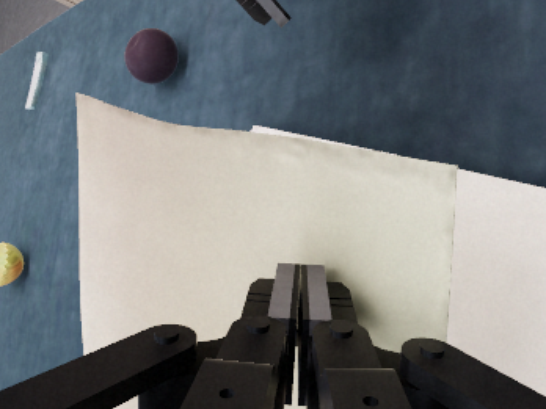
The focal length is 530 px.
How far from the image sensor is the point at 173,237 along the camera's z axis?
221 millimetres

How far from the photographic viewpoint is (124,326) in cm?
26.9

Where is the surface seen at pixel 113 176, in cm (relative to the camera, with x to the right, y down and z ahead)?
(-7.6, -1.4, 25.6)

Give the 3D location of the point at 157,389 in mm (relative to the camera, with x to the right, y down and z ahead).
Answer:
(-22, 36, 106)

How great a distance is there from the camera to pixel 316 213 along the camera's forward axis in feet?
0.517

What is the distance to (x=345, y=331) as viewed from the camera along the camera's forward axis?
0.111 metres

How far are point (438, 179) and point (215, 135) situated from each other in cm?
9.2

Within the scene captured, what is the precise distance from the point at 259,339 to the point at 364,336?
0.073ft

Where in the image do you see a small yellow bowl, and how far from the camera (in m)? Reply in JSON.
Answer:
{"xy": [13, 264], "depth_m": 0.577}

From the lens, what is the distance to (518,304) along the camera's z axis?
219 mm

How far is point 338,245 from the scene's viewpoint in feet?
0.499

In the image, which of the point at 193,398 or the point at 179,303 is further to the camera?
the point at 179,303

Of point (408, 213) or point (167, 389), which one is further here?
point (408, 213)

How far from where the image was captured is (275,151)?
6.58 inches

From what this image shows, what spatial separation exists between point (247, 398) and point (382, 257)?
0.067 metres

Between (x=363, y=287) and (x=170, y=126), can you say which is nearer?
(x=363, y=287)

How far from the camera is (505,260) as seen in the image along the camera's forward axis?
22.6cm

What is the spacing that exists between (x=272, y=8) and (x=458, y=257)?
0.469 feet

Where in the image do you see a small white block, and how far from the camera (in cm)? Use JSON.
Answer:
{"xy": [43, 65], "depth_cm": 68.4}
